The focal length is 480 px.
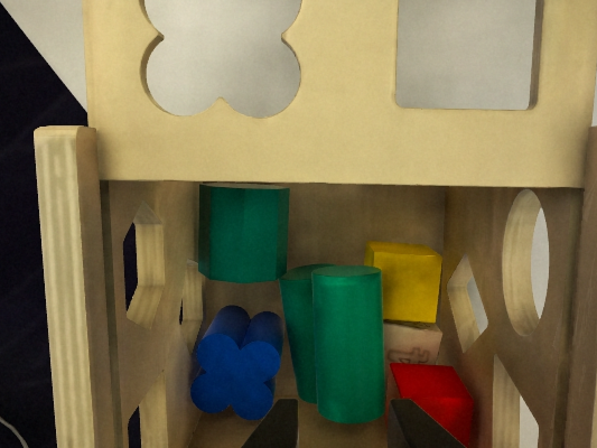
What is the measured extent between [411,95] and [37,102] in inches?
38.07

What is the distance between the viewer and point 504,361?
0.165m

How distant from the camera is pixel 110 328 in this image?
0.130 metres

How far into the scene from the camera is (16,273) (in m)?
1.036

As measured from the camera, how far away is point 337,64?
0.115 m

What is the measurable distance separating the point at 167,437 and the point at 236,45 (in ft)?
0.593

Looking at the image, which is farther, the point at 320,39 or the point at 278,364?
the point at 278,364

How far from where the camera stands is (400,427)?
8.2 cm

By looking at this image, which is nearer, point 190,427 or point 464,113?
point 464,113

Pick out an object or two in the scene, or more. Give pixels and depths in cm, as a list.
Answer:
- green prism block [248, 253]: 20.2 cm
- blue clover block [231, 361]: 20.6 cm
- green cylinder [350, 397]: 19.1 cm
- yellow cube [410, 297]: 21.2 cm

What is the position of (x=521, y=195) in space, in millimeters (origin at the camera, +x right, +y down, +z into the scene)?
(72, -9, 155)

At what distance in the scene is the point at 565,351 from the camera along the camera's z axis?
0.129 metres

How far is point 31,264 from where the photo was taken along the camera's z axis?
1.032 metres

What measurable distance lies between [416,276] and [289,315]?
0.196 ft

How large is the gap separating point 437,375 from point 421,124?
129mm

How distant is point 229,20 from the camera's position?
9.43 inches

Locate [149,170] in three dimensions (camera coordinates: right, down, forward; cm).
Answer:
(-3.7, -1.3, 11.9)
